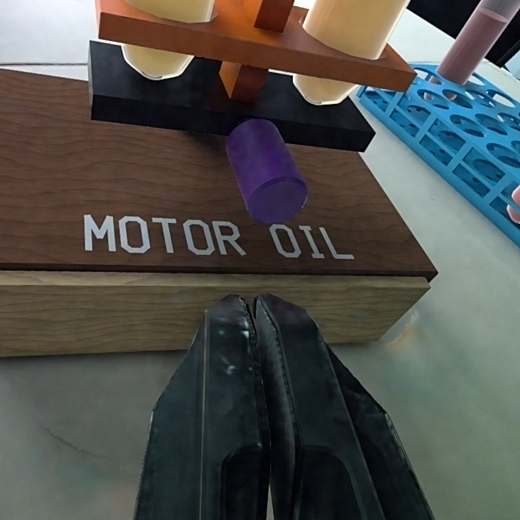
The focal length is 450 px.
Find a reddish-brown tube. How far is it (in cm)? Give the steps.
Pixel: (467, 58)
Opposite edges: (464, 25), (492, 45)
Size in pixels = √((492 − 464)² + (45 − 25)²) = 34 px
Real size ≈ 2.8 cm
Distance from the camera = focal length × real size / size in pixels = 450 × 2.8 / 34 = 37.1 cm
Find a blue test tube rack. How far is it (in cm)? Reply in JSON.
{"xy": [477, 172], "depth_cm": 31.8}
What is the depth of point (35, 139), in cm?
17.4
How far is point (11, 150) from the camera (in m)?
0.166
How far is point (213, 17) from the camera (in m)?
0.133
